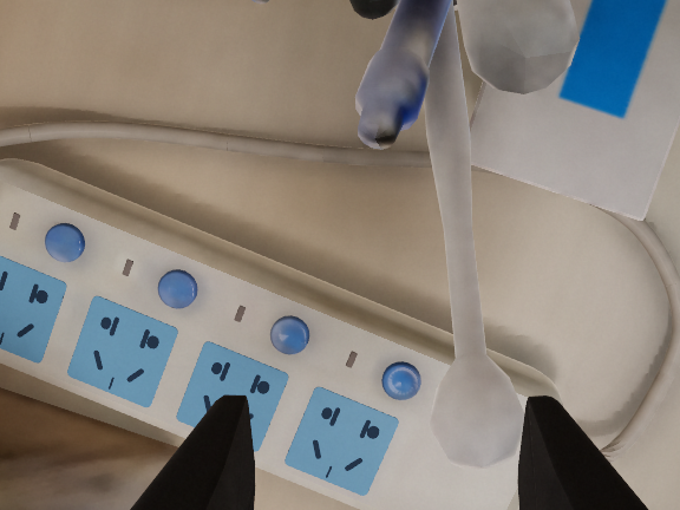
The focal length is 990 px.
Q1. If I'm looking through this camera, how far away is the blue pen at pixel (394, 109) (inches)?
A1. 7.5 inches.

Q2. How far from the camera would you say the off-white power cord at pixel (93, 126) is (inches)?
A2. 14.2 inches.

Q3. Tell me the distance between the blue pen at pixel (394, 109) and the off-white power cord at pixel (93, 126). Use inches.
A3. 7.7 inches.

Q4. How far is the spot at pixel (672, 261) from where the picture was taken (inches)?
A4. 13.8 inches.

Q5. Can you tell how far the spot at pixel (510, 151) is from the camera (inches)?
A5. 10.2 inches.

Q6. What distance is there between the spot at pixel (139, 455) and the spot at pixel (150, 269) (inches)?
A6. 3.2 inches.

